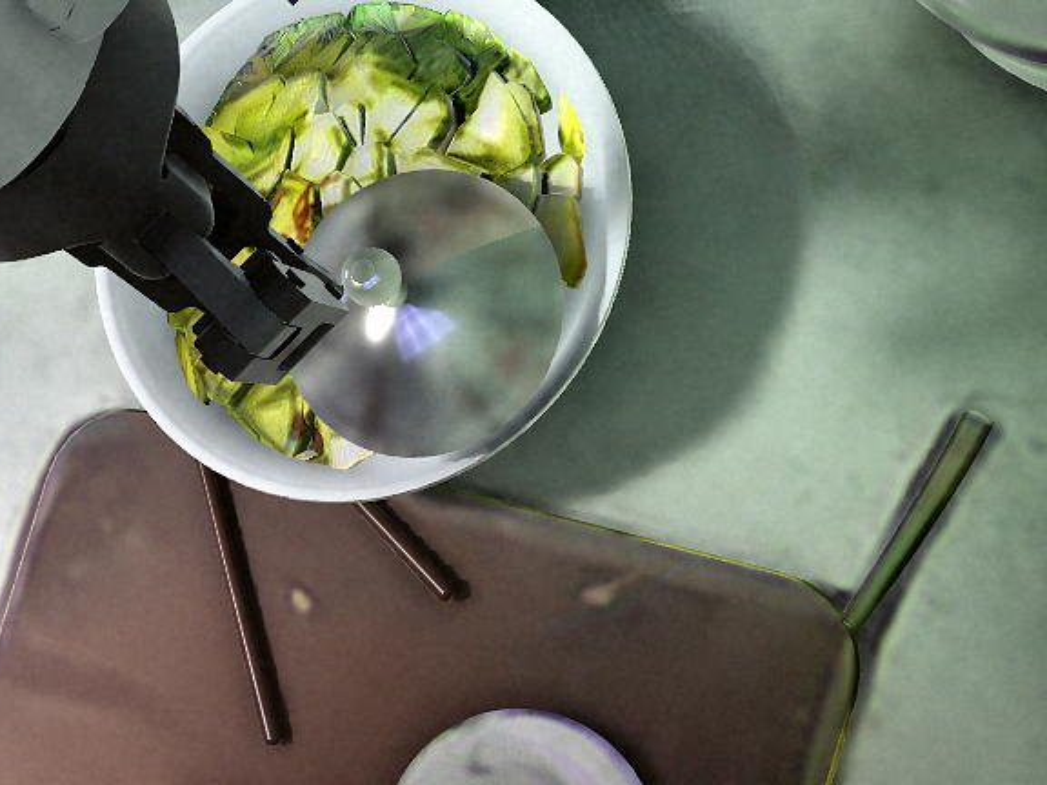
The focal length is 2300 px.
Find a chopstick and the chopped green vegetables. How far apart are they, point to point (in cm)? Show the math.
Chopstick: pixel (444, 584), depth ~ 72.3 cm
Chopped green vegetables: pixel (377, 51), depth ~ 72.5 cm
Gap in the image plane ~ 16.9 cm
Depth gap = 72.5 - 72.3 = 0.2 cm
Total distance = sqrt(gap in the image plane**2 + depth gap**2) = sqrt(16.9**2 + 0.2**2) = 16.9 cm
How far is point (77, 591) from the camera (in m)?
0.775
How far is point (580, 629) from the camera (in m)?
0.714
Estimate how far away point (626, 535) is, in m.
0.715
